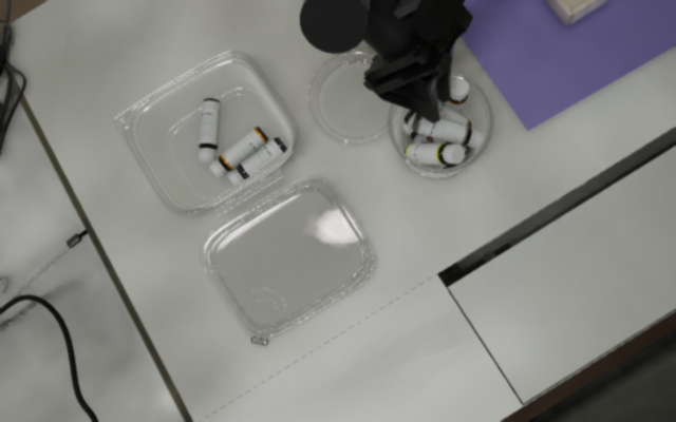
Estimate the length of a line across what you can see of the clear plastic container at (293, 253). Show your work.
Actual size ~ 17.9 cm
Edges: (222, 298), (353, 216)
Apparent size = sqrt((353 - 222)**2 + (298 - 216)**2) = 155 px
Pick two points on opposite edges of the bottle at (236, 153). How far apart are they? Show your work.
Actual size ~ 6.3 cm
Edges: (222, 165), (263, 133)
Apparent size = sqrt((263 - 222)**2 + (165 - 133)**2) = 52 px
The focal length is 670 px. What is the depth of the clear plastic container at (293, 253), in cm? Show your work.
Depth = focal length * actual size / apparent size = 670 * 17.9 / 155 = 77.4 cm
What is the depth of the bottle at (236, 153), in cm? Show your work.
Depth = focal length * actual size / apparent size = 670 * 6.3 / 52 = 81.2 cm
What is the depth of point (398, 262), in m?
0.79
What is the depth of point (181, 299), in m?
0.81
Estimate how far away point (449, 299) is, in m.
0.78
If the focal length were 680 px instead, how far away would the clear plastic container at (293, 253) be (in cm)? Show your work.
Depth = focal length * actual size / apparent size = 680 * 17.9 / 155 = 78.5 cm
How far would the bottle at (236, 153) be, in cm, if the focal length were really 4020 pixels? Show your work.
Depth = focal length * actual size / apparent size = 4020 * 6.3 / 52 = 487.0 cm
